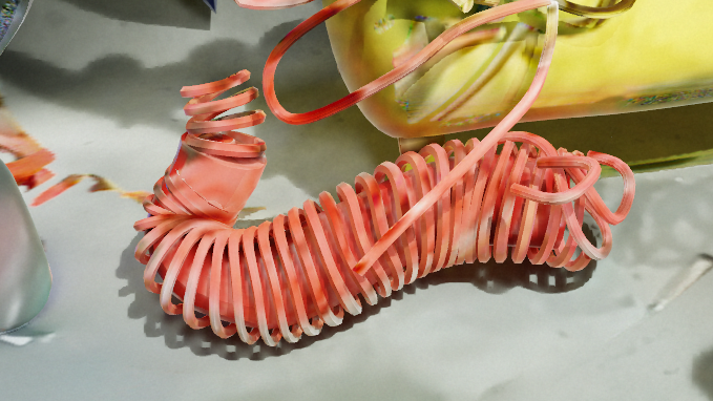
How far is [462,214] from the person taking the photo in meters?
1.006

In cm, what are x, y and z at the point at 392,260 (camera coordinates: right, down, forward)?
(2.9, 4.9, 100.0)

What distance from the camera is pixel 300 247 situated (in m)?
0.985

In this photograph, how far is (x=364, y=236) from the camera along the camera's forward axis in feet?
3.257

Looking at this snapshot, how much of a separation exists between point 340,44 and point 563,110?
7.67 inches

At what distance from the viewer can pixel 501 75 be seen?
3.192 ft

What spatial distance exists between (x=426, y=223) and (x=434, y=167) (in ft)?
0.158

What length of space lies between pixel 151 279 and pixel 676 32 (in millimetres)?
466

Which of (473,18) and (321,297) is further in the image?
(321,297)

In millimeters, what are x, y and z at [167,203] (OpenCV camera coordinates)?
(-156, 2, 1015)

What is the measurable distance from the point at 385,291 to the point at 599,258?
17.7 cm

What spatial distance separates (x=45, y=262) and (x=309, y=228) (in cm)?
24.2

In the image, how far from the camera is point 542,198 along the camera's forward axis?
36.70 inches

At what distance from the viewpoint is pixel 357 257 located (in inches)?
39.57

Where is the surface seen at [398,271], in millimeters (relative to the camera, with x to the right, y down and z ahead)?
(34, 58, 1004)

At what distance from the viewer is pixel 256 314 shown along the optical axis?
38.41 inches

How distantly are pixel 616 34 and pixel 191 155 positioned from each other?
355mm

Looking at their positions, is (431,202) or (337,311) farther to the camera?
(337,311)

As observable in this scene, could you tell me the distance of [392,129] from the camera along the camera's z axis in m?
1.030

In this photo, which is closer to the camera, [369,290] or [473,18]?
[473,18]

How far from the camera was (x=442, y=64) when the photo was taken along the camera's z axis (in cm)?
95.8
